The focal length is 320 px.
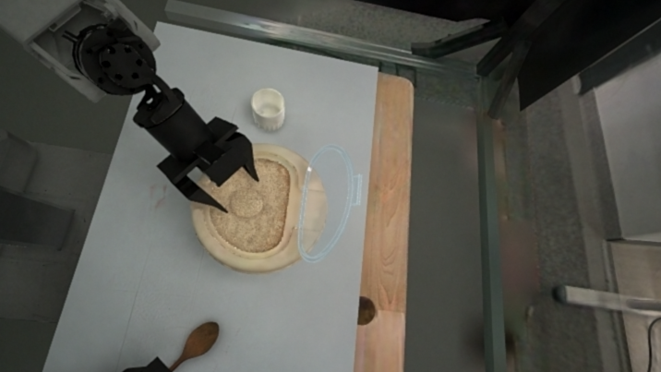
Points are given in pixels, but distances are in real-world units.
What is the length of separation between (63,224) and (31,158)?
0.23 metres

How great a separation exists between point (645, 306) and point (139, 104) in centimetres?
190.7

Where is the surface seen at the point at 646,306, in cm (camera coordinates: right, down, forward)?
(132.8, 50.9, 130.5)

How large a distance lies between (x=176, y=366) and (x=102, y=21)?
0.51 metres

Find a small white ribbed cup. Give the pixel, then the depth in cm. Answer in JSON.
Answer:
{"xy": [262, 110], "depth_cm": 68.3}

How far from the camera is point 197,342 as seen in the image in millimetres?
549

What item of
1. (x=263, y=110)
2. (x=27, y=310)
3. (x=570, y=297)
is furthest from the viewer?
(x=570, y=297)

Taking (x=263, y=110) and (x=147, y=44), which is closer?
(x=147, y=44)

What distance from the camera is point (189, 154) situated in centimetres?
38.7

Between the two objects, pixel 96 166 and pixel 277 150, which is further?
pixel 96 166

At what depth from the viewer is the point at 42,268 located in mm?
915

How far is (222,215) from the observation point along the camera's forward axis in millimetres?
488

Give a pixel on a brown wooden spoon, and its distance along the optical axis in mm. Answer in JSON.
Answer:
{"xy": [198, 340], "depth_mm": 551}

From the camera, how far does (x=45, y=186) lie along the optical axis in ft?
3.20

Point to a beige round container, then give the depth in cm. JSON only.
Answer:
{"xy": [322, 188], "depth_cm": 44.9}

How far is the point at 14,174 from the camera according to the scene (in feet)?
3.03

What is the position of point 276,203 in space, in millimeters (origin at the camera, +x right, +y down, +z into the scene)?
(-86, 28, 505)

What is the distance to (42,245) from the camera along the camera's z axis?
862 millimetres

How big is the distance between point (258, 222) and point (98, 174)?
80.1cm

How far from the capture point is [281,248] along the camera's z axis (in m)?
0.47
